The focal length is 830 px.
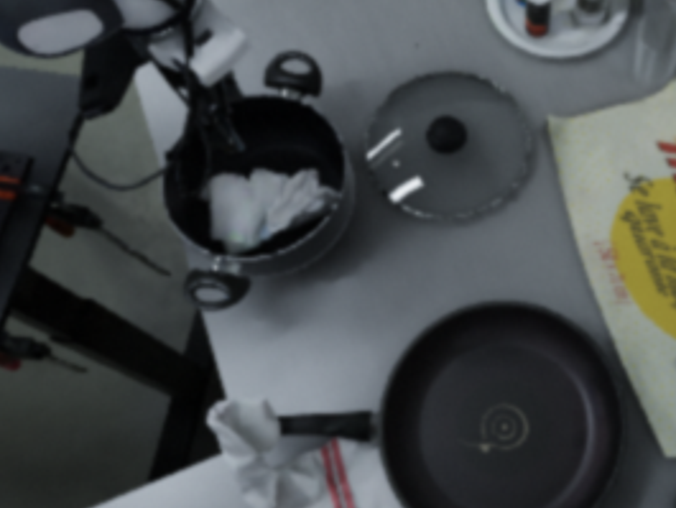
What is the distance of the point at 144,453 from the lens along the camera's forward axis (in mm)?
2148

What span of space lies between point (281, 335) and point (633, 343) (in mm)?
481

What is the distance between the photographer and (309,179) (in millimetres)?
1156

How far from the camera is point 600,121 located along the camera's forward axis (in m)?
1.203

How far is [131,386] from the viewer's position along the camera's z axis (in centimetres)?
221.1

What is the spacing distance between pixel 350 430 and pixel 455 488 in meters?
0.154

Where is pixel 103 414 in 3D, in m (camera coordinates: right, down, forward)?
(-0.536, 0.378, 2.200)

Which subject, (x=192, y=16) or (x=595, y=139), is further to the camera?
(x=595, y=139)

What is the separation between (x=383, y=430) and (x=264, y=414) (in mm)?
147

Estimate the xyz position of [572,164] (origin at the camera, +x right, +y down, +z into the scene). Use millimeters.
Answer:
(344, -131, 1189)

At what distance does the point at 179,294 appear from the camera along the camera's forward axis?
2270mm

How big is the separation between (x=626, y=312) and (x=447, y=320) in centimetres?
24.9

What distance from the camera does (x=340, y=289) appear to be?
120.3 cm

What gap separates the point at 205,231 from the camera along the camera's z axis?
1.263 meters

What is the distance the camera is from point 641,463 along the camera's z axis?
1041mm
